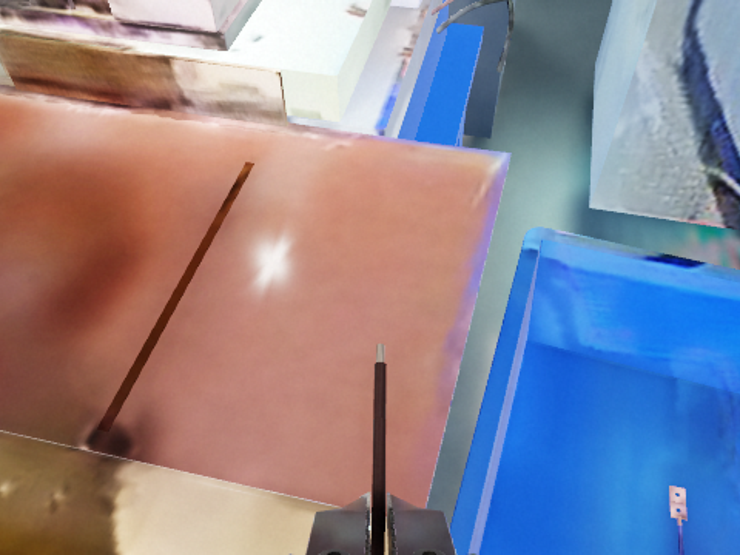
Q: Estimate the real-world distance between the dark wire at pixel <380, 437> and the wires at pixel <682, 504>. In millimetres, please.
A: A string stretched from the dark wire at pixel <380, 437> to the wires at pixel <682, 504> would measure 525 mm.
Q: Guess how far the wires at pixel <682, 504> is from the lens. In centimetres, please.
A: The camera is separated from the wires at pixel <682, 504> by 60.1 cm.
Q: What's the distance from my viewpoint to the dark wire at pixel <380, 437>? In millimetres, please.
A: Looking through the camera, the dark wire at pixel <380, 437> is about 185 mm away.
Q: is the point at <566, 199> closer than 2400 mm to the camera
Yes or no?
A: yes
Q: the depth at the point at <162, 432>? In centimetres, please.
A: The point at <162, 432> lies at roughly 24.9 cm from the camera.
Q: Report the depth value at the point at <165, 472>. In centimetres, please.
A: In this image, the depth of the point at <165, 472> is roughly 23.5 cm.
